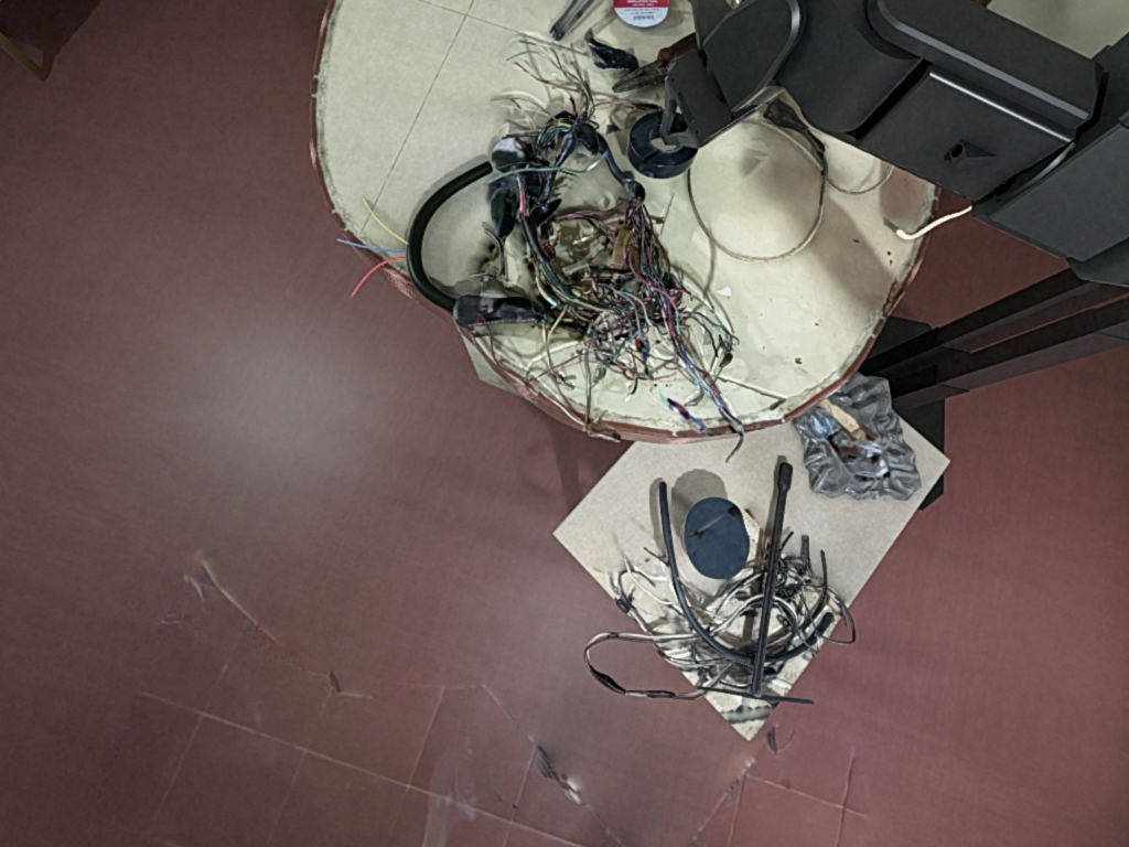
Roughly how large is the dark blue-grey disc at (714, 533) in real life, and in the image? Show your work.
Actual span ≈ 11.6 cm
Edge pixels: (714, 497), (714, 579)
Span in pixels = 579 − 497 = 82 px
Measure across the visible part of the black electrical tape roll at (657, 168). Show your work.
Actual span ≈ 7.1 cm
Edge pixels: (634, 123), (680, 174)
Span in pixels = √((680 − 634)² + (174 − 123)²) = 69 px
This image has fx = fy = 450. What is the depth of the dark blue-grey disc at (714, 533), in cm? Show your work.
Distance = focal length × actual span / span in pixels = 450 × 11.6 / 82 = 63.7 cm
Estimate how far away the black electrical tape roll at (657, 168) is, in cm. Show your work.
Distance = focal length × actual span / span in pixels = 450 × 7.1 / 69 = 46.3 cm
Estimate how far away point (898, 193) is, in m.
0.520
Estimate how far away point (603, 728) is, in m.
1.394
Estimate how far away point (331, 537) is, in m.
1.452
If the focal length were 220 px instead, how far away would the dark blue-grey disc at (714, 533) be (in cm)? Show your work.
Distance = focal length × actual span / span in pixels = 220 × 11.6 / 82 = 31.1 cm
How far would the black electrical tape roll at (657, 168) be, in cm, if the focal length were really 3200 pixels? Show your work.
Distance = focal length × actual span / span in pixels = 3200 × 7.1 / 69 = 329.3 cm
